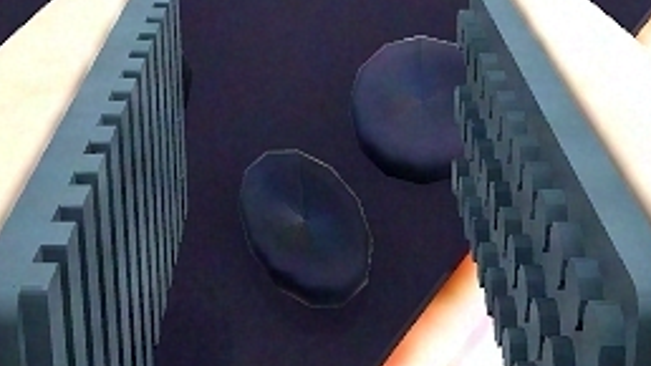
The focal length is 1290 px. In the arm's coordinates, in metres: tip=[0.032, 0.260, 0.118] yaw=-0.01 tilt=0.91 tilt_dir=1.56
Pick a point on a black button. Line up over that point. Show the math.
Black button: pixel (286, 195)
Going straight down, the gripper lands at: (319, 227)
Error right in the image: about -0.003 m
Error up in the image: about 0.004 m
Image right, in the arm's axes = (cos(yaw), sin(yaw)) = (cos(-0.01), sin(-0.01)) = (1.000, -0.010)
Image up, in the arm's axes = (-sin(yaw), cos(yaw)) = (0.010, 1.000)
Move = error right * image right + error up * image up = -0.003 * (1.000, -0.010) + 0.004 * (0.010, 1.000) = (-0.003, 0.004) m
New position = tip + move = (0.032, 0.260) + (-0.003, 0.004) = (0.029, 0.264) m
Distance to move = sqrt((-0.003)^2 + 0.004^2) = 0.005 m
Lined up before moving (within 0.02 m)? 0.005 < 0.02, so yes
